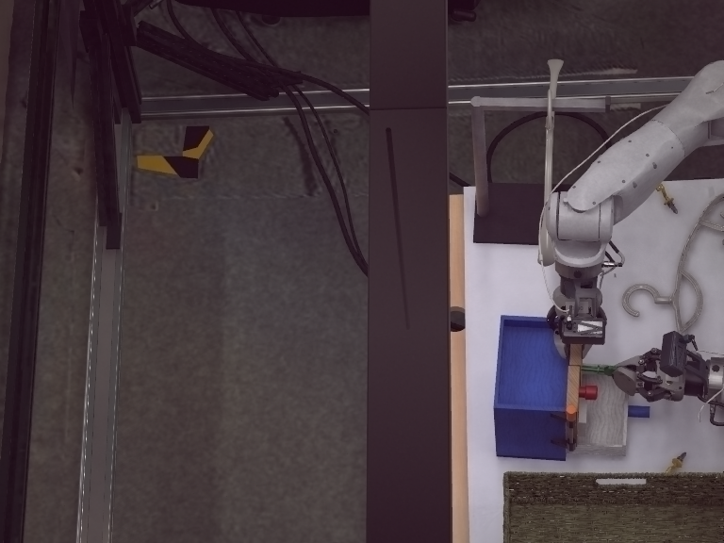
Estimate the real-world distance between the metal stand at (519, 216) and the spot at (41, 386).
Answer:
About 1.13 m
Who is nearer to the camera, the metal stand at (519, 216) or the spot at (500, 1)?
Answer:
The metal stand at (519, 216)
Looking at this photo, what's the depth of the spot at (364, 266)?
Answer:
About 5.48 m
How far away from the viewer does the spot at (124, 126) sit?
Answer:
About 5.64 m
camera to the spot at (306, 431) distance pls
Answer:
About 5.32 m
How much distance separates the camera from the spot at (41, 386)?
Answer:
About 5.39 m
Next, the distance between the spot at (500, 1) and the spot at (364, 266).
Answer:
About 0.70 m
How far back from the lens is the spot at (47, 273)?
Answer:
About 5.52 m
